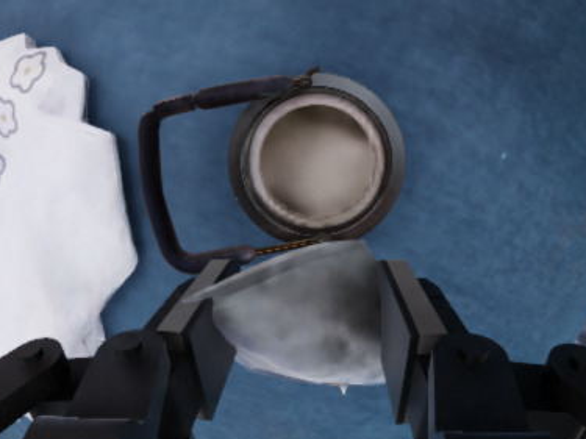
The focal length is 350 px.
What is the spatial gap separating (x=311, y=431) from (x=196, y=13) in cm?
32.7

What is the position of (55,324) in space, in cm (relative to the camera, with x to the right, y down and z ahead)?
(-17.7, 7.2, 20.7)

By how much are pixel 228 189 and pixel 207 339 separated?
15.7 cm

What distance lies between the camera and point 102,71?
0.663 feet

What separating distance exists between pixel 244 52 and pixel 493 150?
163 mm

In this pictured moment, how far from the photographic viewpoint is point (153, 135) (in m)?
0.132

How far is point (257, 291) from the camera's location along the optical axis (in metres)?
0.072

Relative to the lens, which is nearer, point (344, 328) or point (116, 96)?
point (344, 328)

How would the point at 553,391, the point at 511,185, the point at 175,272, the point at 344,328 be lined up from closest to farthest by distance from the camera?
the point at 553,391 → the point at 344,328 → the point at 511,185 → the point at 175,272

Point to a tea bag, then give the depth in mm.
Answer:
(332, 333), 73 mm

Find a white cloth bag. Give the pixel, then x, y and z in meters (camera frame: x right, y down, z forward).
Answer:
(17,274), at (-0.202, 0.034, 0.197)

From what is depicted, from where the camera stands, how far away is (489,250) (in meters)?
0.205

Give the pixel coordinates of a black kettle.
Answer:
(305,125)

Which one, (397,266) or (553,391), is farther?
(397,266)

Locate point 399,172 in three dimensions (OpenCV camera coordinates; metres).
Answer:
(0.046, -0.021, 0.147)

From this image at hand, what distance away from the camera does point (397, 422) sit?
0.057 m

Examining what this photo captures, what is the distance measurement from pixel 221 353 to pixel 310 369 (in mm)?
20

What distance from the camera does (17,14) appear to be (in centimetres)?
19.5

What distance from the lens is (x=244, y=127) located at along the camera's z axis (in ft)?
0.490

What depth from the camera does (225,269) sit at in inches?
3.20
